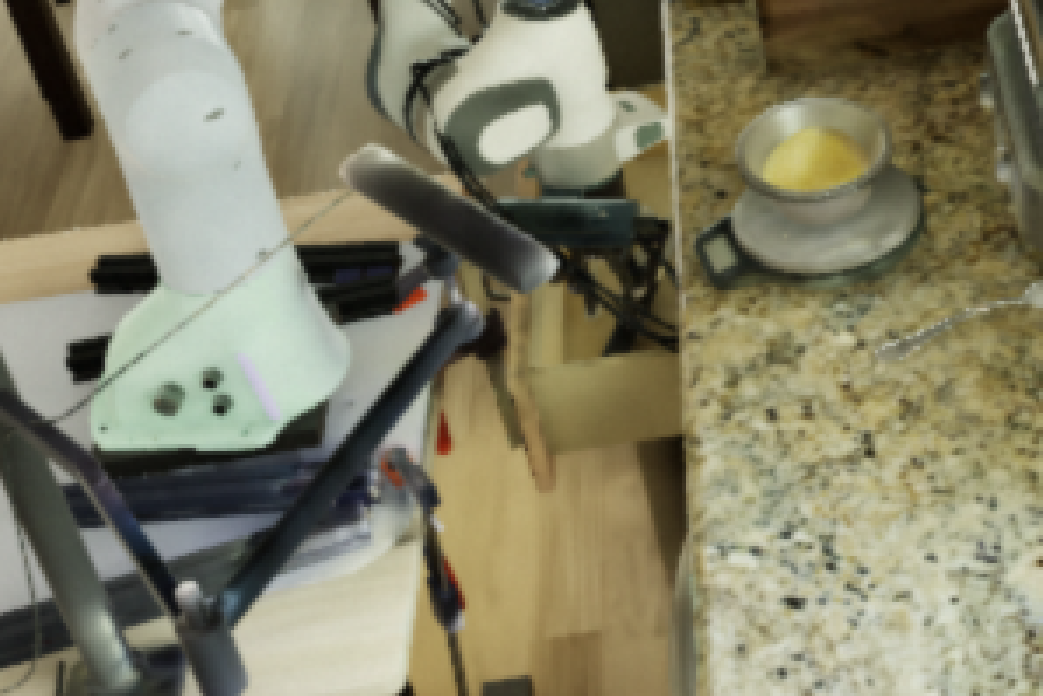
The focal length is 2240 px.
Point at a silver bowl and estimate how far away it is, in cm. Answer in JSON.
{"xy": [764, 127], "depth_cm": 197.9}
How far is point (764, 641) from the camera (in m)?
1.593
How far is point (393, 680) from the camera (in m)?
1.728
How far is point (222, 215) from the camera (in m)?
1.819
